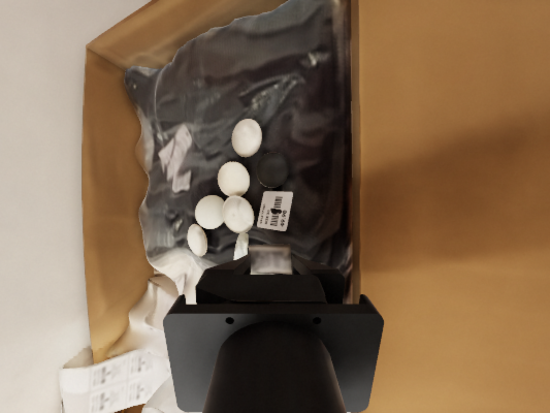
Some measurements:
Between the loose white round tag at (230, 175) and pixel (474, 231), the greater distance from the camera belongs to the loose white round tag at (230, 175).
The distance separating the black round tag at (268, 164) and the white round disc at (205, 216) is roughly 4 in.
The camera depth at the white barcode sticker at (280, 197) is 9 in.
In terms of distance to the camera, between pixel (331, 31) and pixel (169, 18) the larger belongs to pixel (169, 18).
The distance from the camera to the white round disc at (205, 216) is 10 in.
